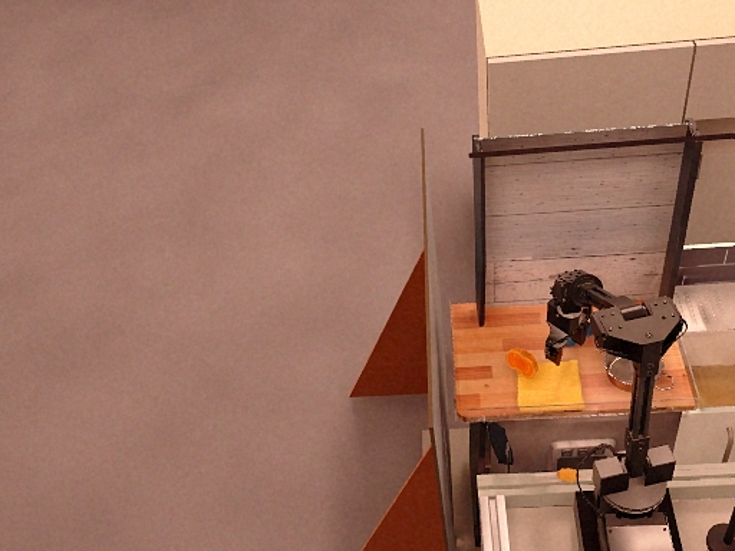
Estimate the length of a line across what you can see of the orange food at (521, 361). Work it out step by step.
Physical size ~ 5.9 cm
Edge pixels: (510, 350), (535, 375)
Size in the image = sqrt((535 - 510)**2 + (375 - 350)**2) = 35 px
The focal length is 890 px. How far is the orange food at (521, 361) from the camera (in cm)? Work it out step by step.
Depth = focal length * physical size / size in the image = 890 * 5.9 / 35 = 150.0 cm
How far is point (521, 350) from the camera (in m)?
1.52
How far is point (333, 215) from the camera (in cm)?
268.8
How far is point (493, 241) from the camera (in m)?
1.54
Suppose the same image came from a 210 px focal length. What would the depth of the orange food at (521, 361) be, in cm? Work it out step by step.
Depth = focal length * physical size / size in the image = 210 * 5.9 / 35 = 35.4 cm
